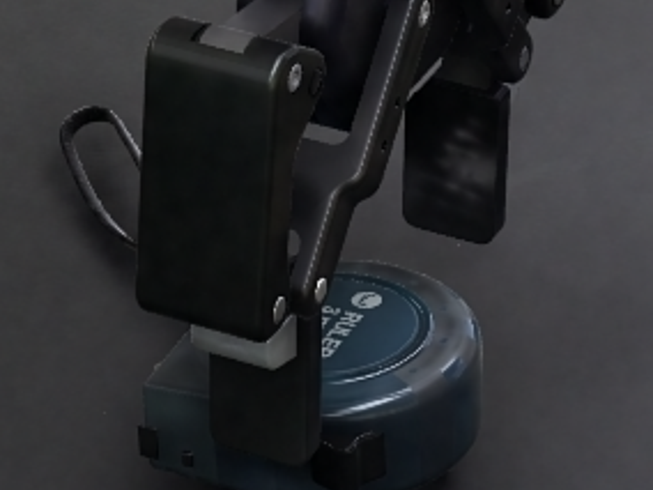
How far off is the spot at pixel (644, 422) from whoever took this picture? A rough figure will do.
84 cm
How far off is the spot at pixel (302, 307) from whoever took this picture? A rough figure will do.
74 cm
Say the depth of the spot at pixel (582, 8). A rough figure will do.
99 cm
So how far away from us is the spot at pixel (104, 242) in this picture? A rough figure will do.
89 cm
